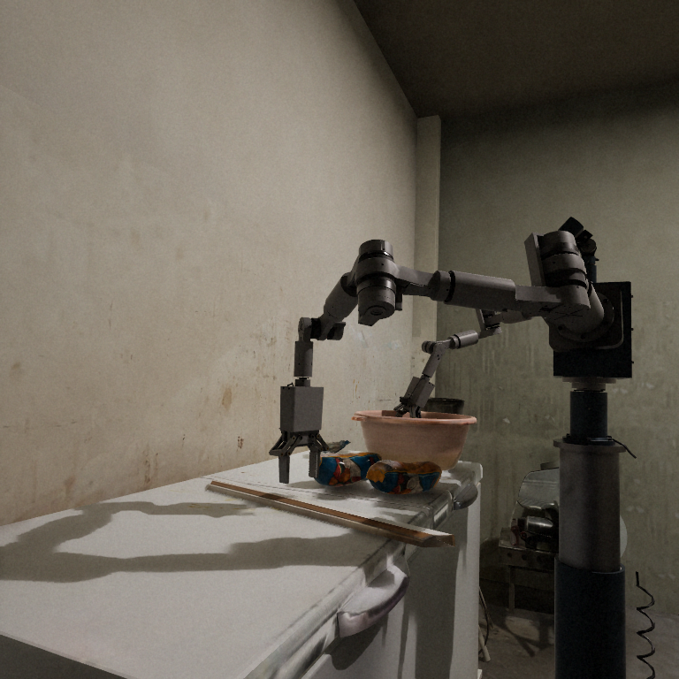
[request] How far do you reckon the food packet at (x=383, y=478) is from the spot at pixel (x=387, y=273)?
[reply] 0.610 m
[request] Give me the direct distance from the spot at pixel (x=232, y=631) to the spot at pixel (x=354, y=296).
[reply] 0.587 m
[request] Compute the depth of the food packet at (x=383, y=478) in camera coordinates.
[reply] 1.264 m
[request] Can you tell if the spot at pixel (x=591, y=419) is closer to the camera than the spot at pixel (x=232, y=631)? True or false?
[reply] False
